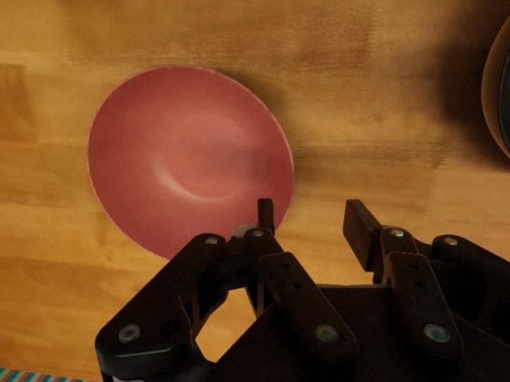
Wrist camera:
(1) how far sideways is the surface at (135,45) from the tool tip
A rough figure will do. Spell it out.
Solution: five inches to the left
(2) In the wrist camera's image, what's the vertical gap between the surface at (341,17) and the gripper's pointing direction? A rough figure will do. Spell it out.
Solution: four inches up
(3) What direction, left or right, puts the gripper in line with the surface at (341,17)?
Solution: right
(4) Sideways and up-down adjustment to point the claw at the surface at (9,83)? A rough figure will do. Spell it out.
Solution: eleven inches to the left, then two inches up
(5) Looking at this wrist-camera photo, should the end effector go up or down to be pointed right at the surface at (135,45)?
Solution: up
